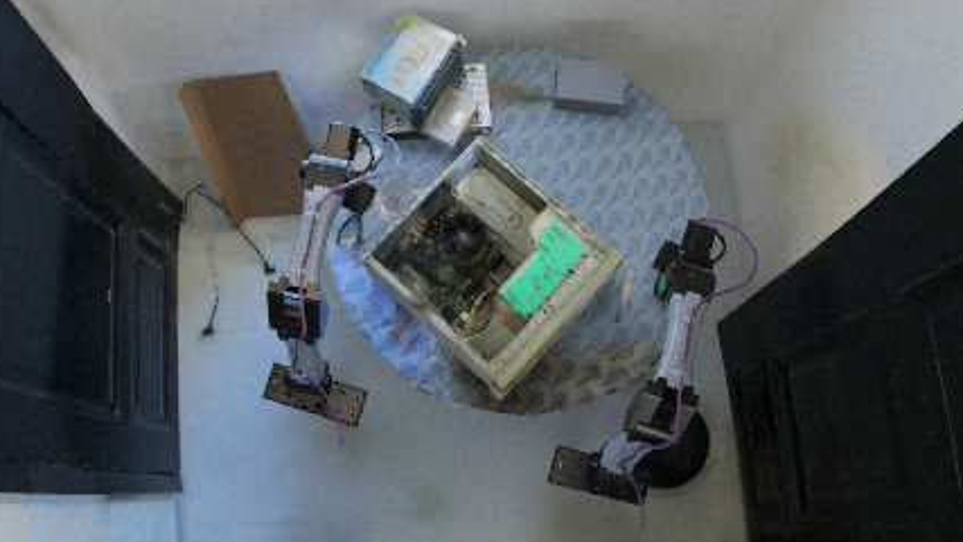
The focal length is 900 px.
How far away does the brown rectangular panel @ (240, 136) sit from the point where this was shot (metres)?
Answer:
Somewhere near 2.42 m.
What's the actual width of the beige computer case @ (578, 260) (metres)?
Answer:
Something like 0.39 m.
Let's figure out how wide the silver car stereo @ (416, 80) is. [metres]
Answer:
roughly 0.17 m
